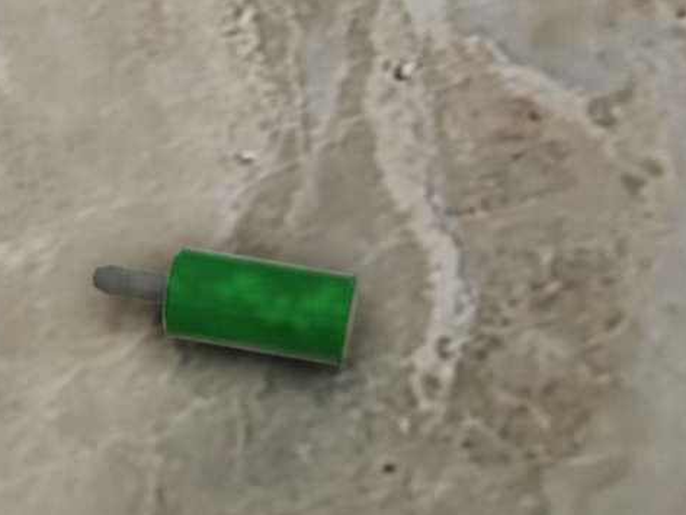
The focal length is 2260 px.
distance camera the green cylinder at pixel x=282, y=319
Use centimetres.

36.1 cm

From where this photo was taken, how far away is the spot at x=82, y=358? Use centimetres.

37.2 cm

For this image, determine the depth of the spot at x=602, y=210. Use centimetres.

38.6 cm

